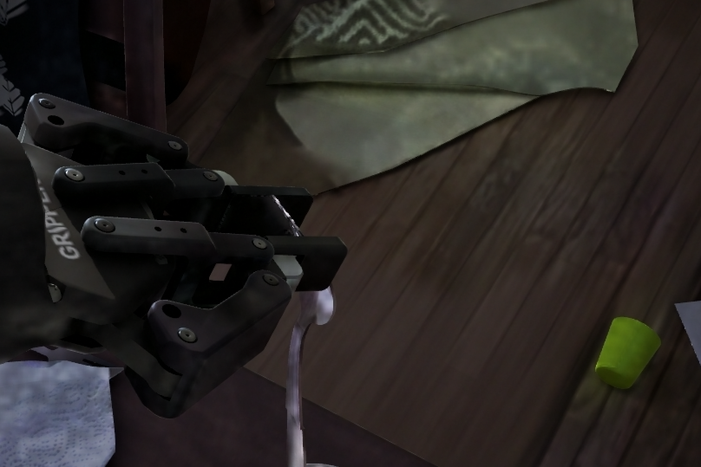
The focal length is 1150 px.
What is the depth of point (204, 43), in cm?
220.4
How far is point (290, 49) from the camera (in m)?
2.145
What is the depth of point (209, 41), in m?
2.208
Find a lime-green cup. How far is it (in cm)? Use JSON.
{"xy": [622, 339], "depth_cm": 169.0}
